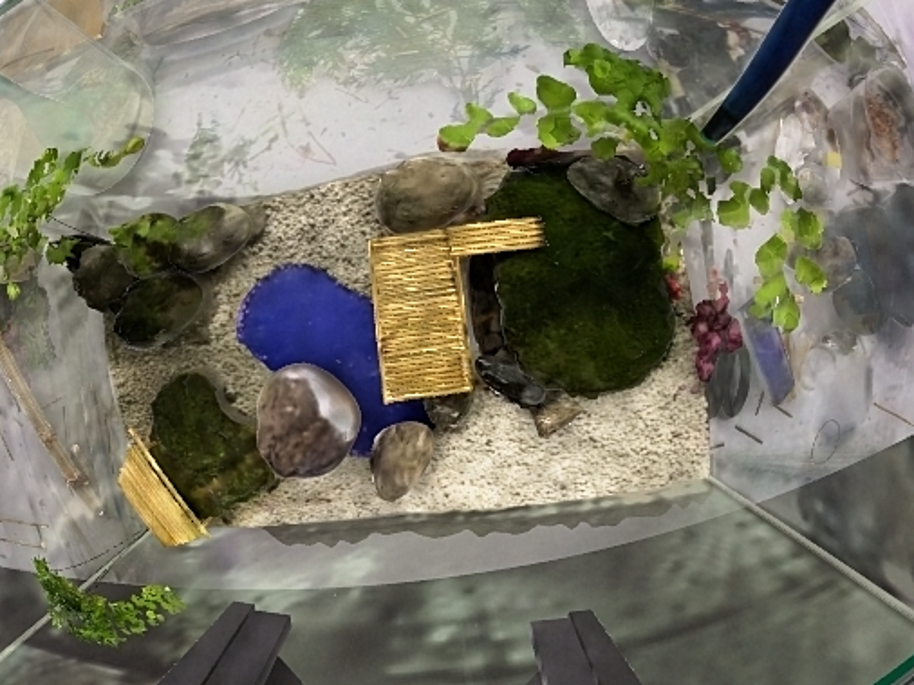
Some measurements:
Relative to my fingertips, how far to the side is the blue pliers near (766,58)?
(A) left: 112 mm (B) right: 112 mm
(B) right: 112 mm
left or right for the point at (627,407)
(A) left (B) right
(B) right
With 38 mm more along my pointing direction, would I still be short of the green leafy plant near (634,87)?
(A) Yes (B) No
(A) Yes
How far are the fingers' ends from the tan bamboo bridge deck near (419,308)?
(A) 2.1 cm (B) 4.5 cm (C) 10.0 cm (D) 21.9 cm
(D) 21.9 cm
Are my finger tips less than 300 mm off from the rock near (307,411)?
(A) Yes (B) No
(A) Yes
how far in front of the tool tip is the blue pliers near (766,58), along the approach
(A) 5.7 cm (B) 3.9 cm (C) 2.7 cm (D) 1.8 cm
(B) 3.9 cm
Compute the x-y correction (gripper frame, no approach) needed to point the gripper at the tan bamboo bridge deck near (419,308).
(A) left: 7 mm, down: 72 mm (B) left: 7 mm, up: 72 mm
(B) left: 7 mm, up: 72 mm
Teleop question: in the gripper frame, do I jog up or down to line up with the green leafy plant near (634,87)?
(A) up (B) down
(A) up
